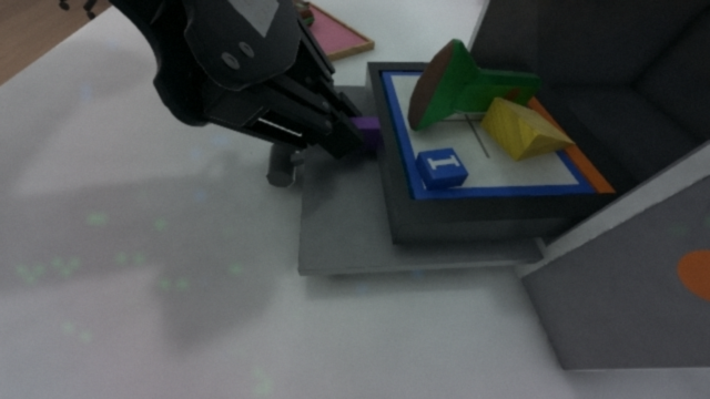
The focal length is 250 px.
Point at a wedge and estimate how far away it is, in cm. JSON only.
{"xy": [535, 137], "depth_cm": 10.3}
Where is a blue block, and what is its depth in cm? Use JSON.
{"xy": [439, 177], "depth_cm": 9.7}
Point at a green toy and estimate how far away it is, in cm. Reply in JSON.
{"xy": [452, 74], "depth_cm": 10.1}
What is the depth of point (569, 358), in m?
0.102
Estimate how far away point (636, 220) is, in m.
0.078
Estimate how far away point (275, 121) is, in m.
0.099
